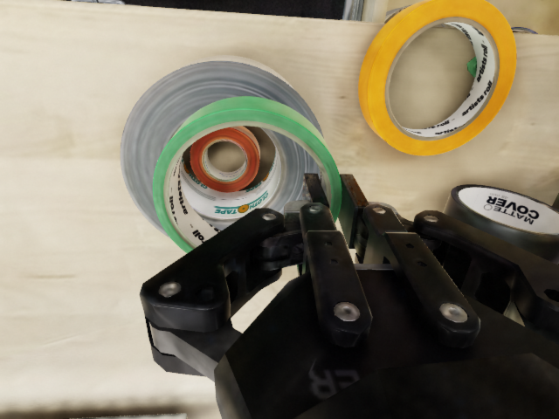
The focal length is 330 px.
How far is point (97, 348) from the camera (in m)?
0.366
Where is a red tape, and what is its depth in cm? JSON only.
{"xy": [222, 178], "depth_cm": 26.3}
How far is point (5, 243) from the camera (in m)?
0.295
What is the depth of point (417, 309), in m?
0.083
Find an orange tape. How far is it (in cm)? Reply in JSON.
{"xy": [479, 24], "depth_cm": 21.6}
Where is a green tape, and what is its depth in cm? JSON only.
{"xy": [286, 118], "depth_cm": 13.9}
